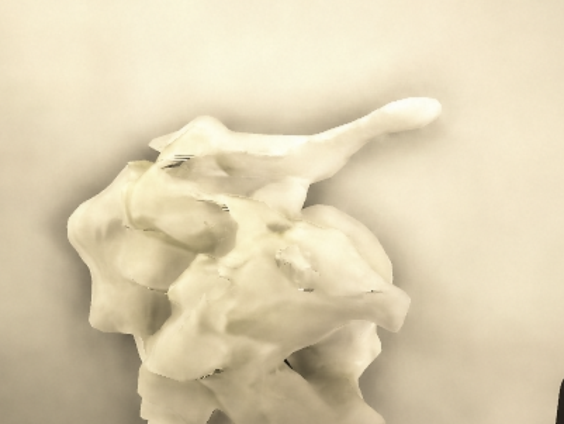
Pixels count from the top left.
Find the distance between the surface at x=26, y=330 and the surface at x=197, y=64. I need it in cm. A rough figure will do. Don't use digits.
six centimetres

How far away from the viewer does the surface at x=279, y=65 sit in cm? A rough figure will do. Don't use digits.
eleven centimetres

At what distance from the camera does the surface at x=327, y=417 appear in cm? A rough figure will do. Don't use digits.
eleven centimetres

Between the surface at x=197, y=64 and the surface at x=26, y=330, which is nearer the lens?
the surface at x=197, y=64

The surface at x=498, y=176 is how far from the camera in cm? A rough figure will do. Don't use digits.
twelve centimetres

